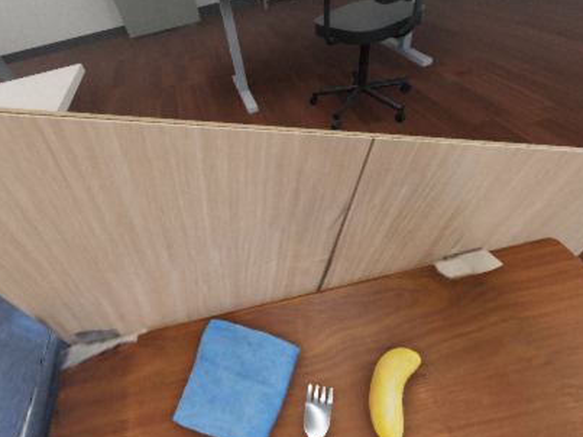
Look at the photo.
<question>From the camera, how far is the blue cloth at pixel 233,402 (inches)? Use a full sentence.</question>
<answer>The picture puts the blue cloth at pixel 233,402 at a depth of 11.0 inches.</answer>
<question>What distance is point 557,142 from the camera at (inches)? Use a full sentence.</question>
<answer>The distance between the lens and point 557,142 is 60.0 inches.</answer>
<question>Need depth of the yellow banana at pixel 394,381 from the camera. Report lengths in inches. Use a full sentence.</question>
<answer>Seen from the camera, the yellow banana at pixel 394,381 lies at a depth of 10.4 inches.</answer>
<question>Give me the range from the camera to point 527,271. Report lengths in inches. Use a full sentence.</question>
<answer>The camera is separated from point 527,271 by 14.3 inches.</answer>
